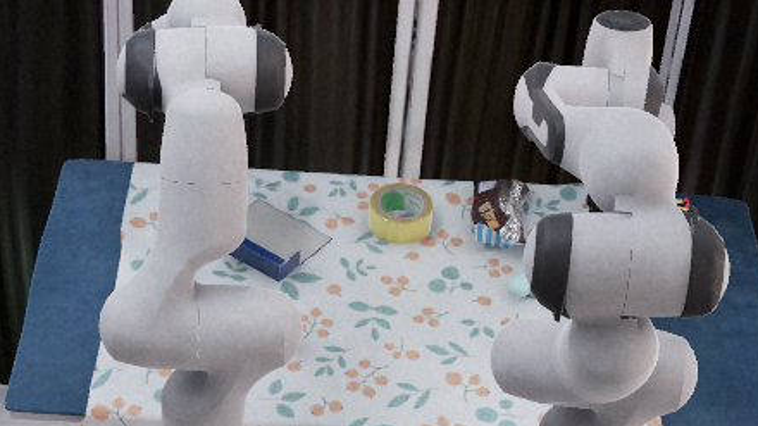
1. To pick up the yellow tape roll @ [414, 233], how wide is it across?
roughly 0.10 meters
2. What's the distance to the spectacle case @ [274, 238] from the camera position?
roughly 2.97 meters
